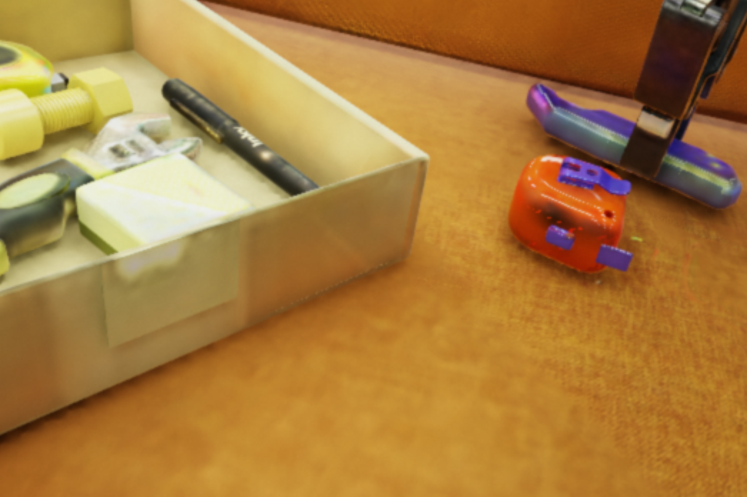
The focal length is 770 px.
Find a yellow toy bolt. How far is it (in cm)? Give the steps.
Pixel: (9, 132)
Opposite edges: (26, 95), (39, 148)
Apparent span = sqrt((39 - 26)^2 + (148 - 95)^2) = 55 px
Real span ≈ 2.3 cm
Distance = focal length * real span / apparent span = 770 * 2.3 / 55 = 32.2 cm
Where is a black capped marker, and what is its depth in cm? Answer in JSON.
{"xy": [179, 92], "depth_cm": 39.7}
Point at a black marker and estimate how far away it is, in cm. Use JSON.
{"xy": [256, 156], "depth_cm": 36.8}
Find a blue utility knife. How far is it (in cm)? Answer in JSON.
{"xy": [603, 129], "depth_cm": 44.7}
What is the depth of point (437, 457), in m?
0.265
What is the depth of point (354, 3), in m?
0.572
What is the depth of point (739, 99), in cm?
57.4
